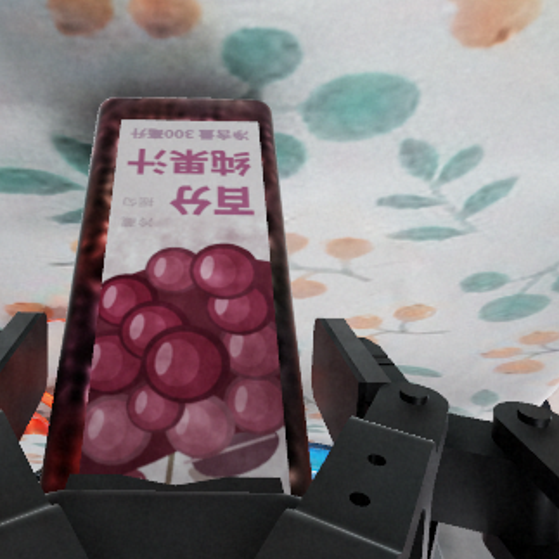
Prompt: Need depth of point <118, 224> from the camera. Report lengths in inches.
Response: About 5.4 inches from the camera.

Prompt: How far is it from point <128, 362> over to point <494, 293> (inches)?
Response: I get 9.3 inches.

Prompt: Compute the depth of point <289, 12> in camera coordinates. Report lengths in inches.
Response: Looks like 5.7 inches.

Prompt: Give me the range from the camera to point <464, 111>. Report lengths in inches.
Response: Looks like 7.4 inches.

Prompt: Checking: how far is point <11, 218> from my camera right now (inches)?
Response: Roughly 8.6 inches.

